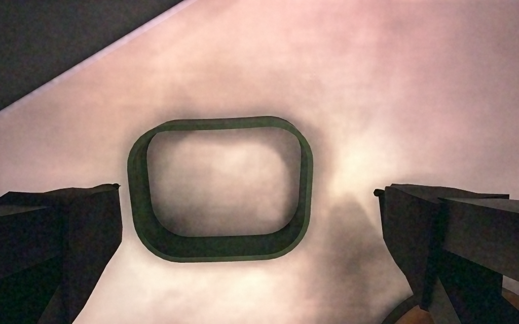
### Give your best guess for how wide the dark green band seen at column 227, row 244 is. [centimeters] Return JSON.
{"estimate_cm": 4.6}

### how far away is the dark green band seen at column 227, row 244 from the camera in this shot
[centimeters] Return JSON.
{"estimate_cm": 14.3}

